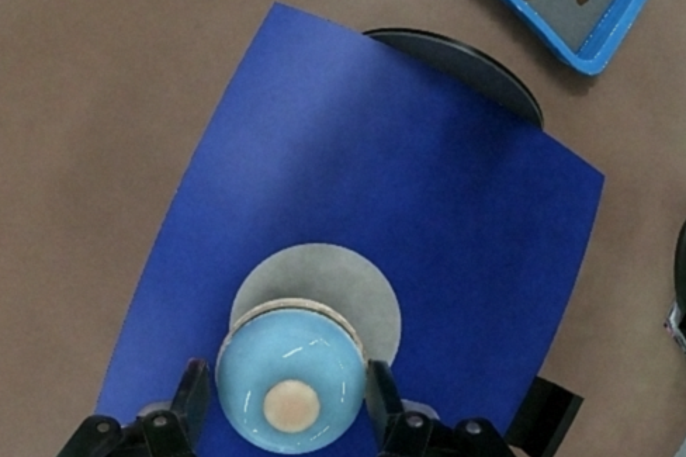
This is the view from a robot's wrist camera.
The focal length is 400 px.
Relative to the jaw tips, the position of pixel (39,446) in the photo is lower.
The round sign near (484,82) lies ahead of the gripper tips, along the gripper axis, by 5.2 centimetres.
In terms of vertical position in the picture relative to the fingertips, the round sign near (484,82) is further up.
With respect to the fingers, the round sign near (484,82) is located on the right.
